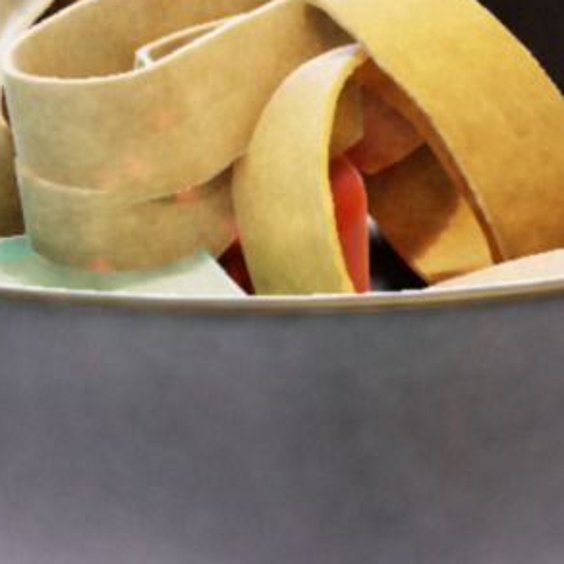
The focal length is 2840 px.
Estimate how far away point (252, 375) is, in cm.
19.1
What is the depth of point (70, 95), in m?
0.264
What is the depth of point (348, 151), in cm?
30.4
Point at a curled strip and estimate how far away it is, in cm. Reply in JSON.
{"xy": [532, 161], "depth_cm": 27.4}
